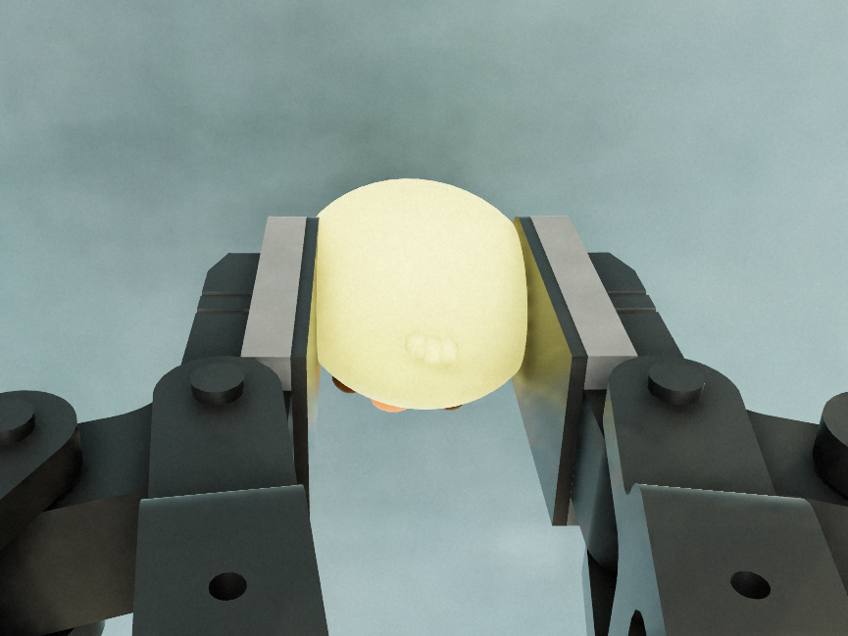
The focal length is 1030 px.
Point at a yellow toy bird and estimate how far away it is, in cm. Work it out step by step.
Location: (398, 316)
Edge pixels: (422, 179), (422, 409)
Size in the image = 409 − 179 = 230 px
Real size ≈ 2.9 cm
Depth = focal length × real size ÷ size in the image = 1030 × 2.9 ÷ 230 = 13.0 cm
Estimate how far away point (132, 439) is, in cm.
9.7
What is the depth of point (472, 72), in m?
0.166
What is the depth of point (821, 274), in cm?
18.4
